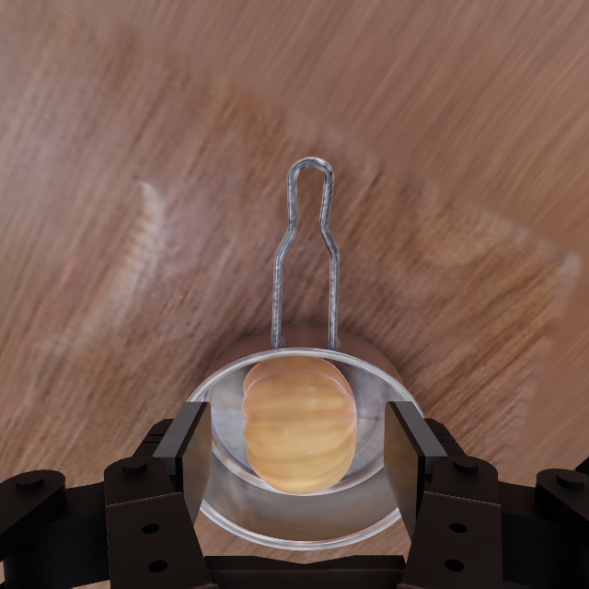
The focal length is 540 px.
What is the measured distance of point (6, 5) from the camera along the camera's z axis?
170mm

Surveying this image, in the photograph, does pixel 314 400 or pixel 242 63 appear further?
pixel 314 400

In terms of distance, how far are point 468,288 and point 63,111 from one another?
15.9cm

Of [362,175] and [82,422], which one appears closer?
[362,175]

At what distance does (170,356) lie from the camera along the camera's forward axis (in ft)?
0.734

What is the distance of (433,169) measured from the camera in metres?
0.188

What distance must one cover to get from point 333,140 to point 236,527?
6.26 inches

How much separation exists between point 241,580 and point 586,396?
199mm

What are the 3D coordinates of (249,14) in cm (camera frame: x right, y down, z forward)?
(-1.4, -8.8, 16.9)

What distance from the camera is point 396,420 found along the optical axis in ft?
0.453

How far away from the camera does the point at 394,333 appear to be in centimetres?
21.7

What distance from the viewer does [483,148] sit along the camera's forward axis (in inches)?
7.28

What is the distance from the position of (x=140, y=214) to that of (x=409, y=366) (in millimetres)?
123

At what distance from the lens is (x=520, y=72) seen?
0.572ft

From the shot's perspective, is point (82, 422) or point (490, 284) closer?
point (490, 284)

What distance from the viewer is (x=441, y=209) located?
0.194m

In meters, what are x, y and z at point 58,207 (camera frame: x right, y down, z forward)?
(-0.087, -0.032, 0.198)
